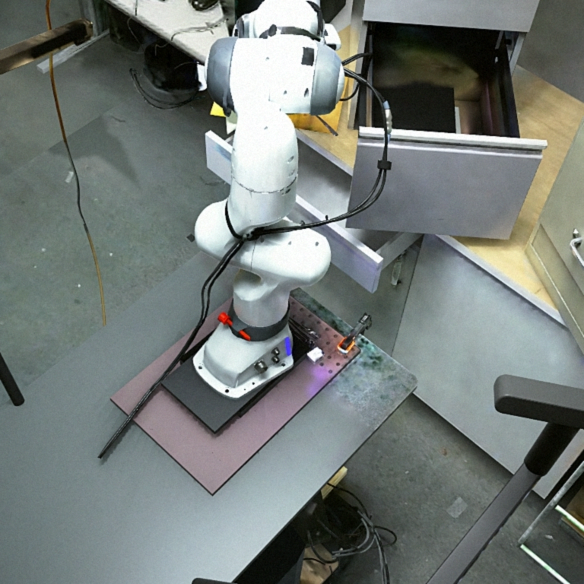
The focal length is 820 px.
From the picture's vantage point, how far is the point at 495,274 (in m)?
1.904

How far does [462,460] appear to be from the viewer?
2.561 meters

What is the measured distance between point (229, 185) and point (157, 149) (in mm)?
354

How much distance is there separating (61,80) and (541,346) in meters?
2.454

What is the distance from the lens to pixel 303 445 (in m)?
1.673

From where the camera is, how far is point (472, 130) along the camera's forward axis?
206.4cm

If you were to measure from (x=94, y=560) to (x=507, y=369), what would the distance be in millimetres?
1147

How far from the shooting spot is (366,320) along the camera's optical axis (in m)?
1.806

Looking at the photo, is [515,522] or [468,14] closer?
[468,14]

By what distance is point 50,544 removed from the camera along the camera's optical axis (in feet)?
5.036

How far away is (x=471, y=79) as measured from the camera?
2068mm

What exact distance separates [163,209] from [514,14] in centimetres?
166.2

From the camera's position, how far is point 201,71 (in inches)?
135.87

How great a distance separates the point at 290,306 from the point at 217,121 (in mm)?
1746

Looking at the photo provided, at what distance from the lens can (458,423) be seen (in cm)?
247.1

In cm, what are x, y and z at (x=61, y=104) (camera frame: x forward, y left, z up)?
(342.6, 96.9, 78.7)

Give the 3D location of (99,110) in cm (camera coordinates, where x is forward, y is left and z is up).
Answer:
(341.4, 80.6, 75.9)

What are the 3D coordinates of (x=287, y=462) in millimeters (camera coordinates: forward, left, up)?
(1651, 8, -345)

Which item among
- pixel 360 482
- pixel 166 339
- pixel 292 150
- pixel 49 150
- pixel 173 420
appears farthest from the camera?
pixel 49 150

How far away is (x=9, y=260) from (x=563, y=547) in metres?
2.086

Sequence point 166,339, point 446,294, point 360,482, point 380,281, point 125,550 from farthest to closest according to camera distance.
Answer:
point 360,482 → point 380,281 → point 446,294 → point 166,339 → point 125,550

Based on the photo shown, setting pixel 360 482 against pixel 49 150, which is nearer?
pixel 360 482
